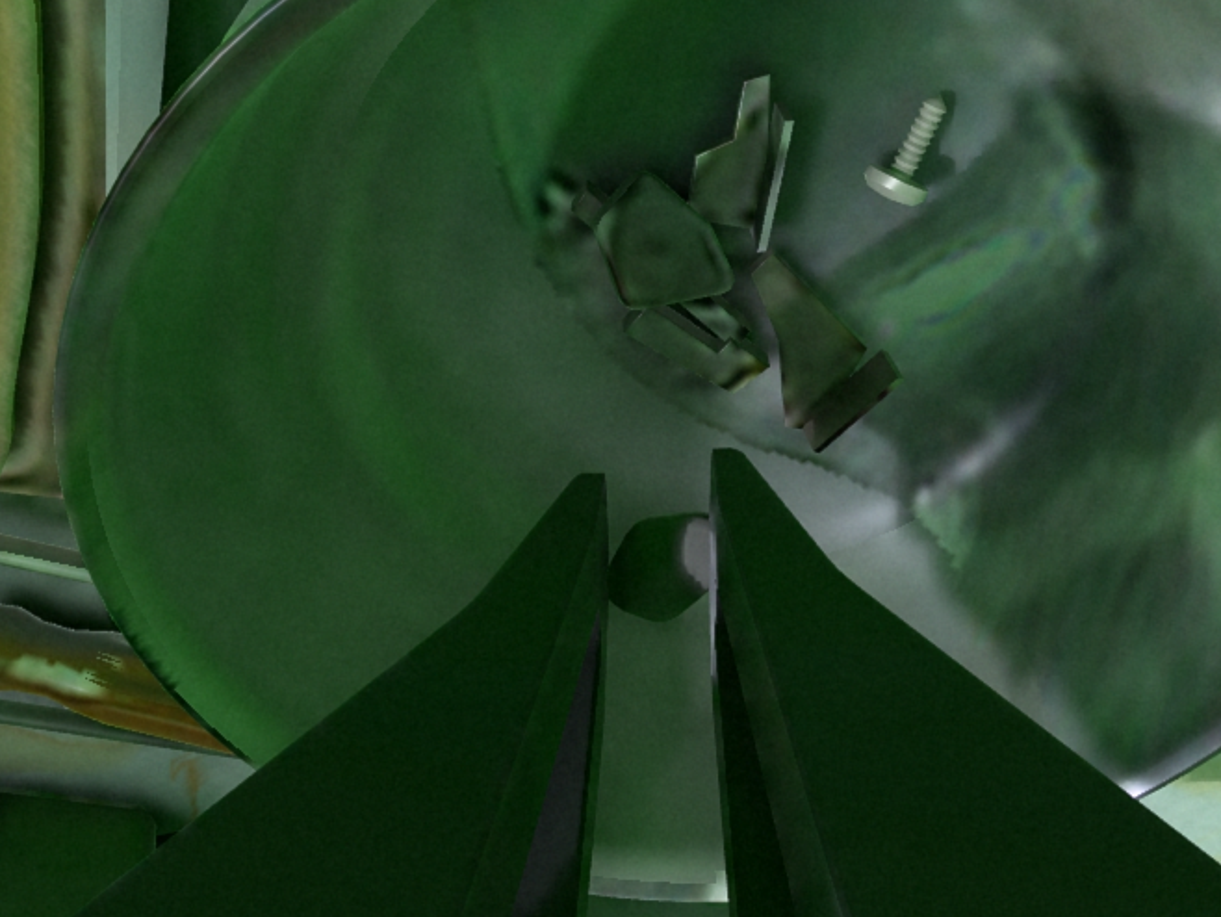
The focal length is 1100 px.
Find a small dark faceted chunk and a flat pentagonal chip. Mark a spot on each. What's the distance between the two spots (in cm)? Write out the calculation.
Small dark faceted chunk: at (661, 563), depth ≈ 11.8 cm
Flat pentagonal chip: at (680, 268), depth ≈ 13.4 cm
Gap across the image ≈ 3.3 cm
Depth gap = 13.4 - 11.8 = 1.6 cm
Straight-line distance = sqrt(gap across the image^2 + depth gap^2) = sqrt(3.3^2 + 1.6^2) = 3.7 cm
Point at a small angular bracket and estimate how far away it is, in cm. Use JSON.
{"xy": [813, 336], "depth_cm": 14.5}
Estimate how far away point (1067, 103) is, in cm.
12.8
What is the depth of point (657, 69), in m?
0.126
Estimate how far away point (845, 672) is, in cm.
6.5
